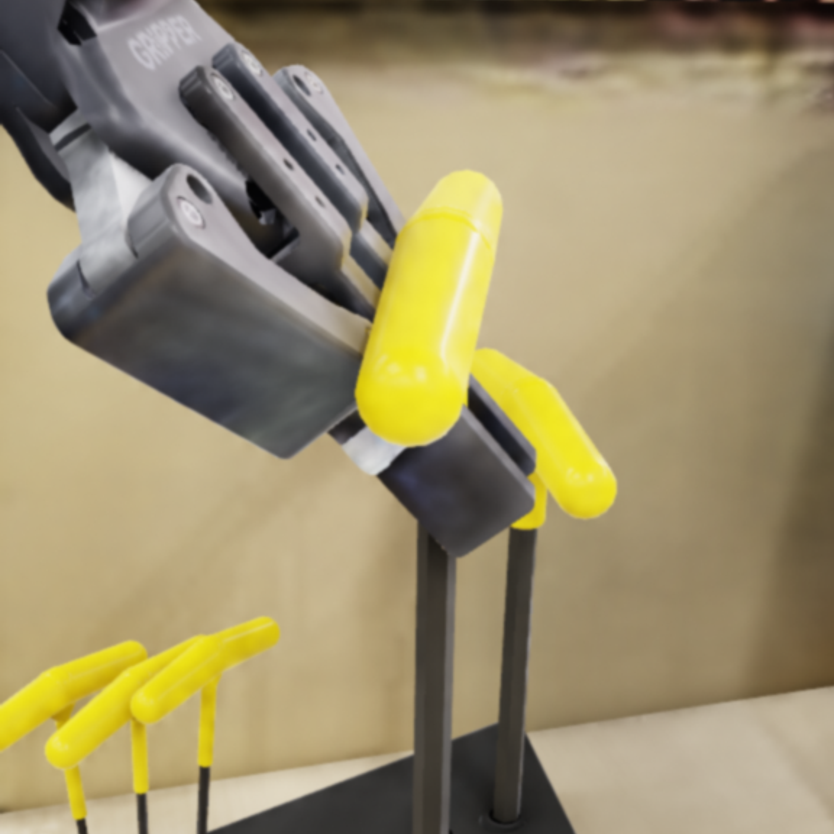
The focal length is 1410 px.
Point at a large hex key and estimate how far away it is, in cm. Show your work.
Location: (449, 306)
Endpoints: (380, 296), (481, 318)
Size in the image = sqrt((481 - 380)**2 + (318 - 296)**2) = 103 px
True size ~ 1.8 cm
Distance = focal length * true size / size in the image = 1410 * 1.8 / 103 = 24.6 cm
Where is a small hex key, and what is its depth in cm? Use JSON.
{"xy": [158, 698], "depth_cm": 43.2}
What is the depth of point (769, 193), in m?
0.59
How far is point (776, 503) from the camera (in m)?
0.65
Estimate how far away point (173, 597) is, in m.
0.57
